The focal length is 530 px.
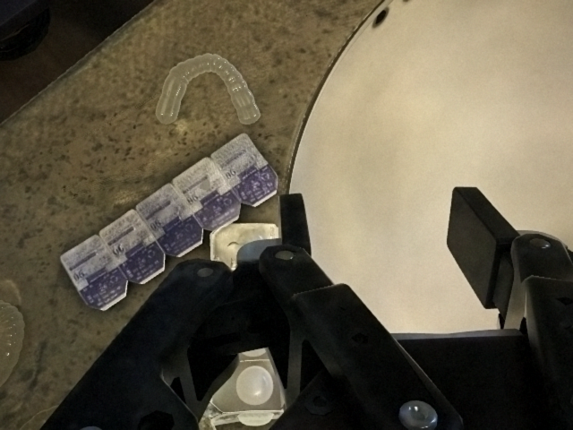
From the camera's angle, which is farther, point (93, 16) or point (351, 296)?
point (93, 16)

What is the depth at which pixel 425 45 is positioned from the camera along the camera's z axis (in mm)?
452

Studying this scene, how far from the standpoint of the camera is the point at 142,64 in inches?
14.12

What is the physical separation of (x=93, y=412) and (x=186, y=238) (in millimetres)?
260

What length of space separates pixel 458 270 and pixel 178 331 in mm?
427

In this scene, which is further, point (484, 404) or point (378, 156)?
point (378, 156)

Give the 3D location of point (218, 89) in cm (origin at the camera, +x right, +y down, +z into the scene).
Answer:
(-4.7, -8.5, 35.7)

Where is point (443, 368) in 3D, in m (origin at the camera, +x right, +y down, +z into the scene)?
(0.028, 0.027, 0.092)

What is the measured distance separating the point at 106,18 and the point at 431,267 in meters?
1.04

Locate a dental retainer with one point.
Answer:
(243, 102)

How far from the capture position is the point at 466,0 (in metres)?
0.44

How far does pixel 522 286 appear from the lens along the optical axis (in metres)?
0.11

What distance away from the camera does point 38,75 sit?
3.938ft

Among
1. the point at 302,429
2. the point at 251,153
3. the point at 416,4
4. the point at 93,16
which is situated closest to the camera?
the point at 302,429

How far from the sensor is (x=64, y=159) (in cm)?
35.4

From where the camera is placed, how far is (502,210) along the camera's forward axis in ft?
1.61

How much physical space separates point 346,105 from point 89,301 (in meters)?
0.25

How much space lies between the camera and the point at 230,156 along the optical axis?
1.131 feet
